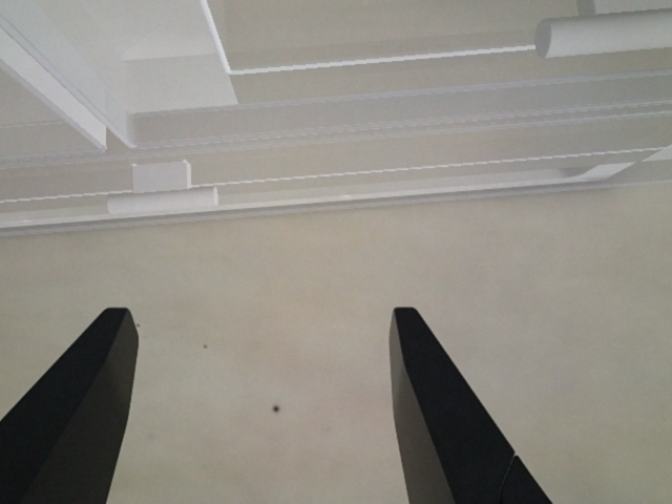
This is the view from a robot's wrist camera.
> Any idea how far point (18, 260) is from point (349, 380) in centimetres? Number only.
15.8
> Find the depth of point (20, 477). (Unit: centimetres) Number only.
7.5
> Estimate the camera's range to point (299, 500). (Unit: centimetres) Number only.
24.5
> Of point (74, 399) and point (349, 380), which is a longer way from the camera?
point (349, 380)
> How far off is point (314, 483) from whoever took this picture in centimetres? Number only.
24.7
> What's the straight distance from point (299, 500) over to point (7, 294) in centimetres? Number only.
15.8
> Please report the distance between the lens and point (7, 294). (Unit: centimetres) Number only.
25.4
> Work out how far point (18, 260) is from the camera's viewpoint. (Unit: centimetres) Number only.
25.6
